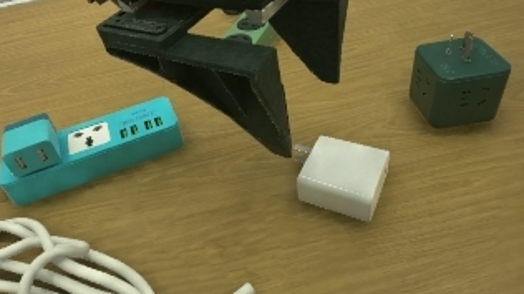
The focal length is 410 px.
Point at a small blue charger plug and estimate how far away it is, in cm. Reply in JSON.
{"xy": [20, 138], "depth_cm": 32.9}
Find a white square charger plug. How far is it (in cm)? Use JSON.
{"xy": [334, 178], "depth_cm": 28.9}
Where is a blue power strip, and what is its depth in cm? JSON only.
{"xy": [98, 147], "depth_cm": 35.1}
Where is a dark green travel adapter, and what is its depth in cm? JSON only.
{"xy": [453, 87], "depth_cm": 31.5}
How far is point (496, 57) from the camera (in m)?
0.322
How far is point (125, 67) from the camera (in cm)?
51.3
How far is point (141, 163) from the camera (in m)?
0.372
